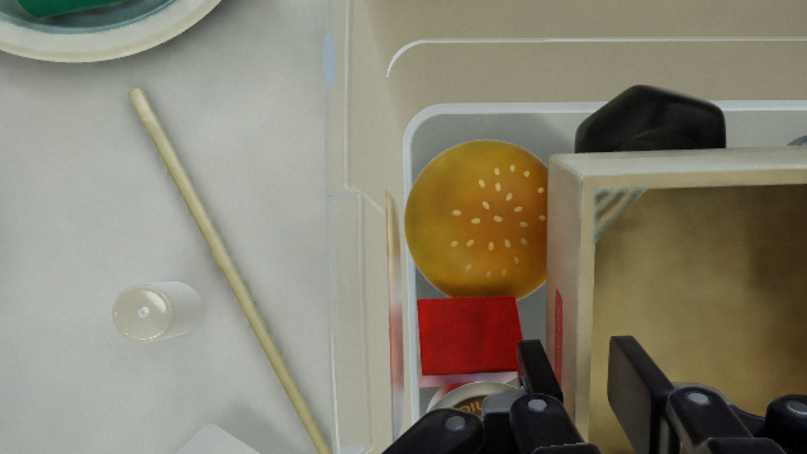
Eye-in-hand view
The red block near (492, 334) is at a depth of 21.8cm.
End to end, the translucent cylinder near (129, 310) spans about 3.7cm.
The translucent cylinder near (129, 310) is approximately 2.1cm in width.
